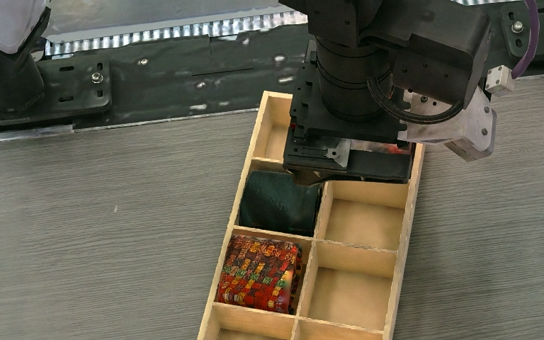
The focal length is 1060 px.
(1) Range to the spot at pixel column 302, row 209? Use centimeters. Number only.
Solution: 96.2
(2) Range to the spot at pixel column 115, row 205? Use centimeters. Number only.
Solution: 105.3
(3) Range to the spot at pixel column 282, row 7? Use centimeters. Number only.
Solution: 116.5
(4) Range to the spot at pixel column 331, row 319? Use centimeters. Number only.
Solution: 96.6
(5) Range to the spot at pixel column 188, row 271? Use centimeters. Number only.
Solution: 100.9
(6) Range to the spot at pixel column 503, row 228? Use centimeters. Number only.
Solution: 100.7
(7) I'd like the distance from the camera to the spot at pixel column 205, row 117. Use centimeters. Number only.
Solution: 109.9
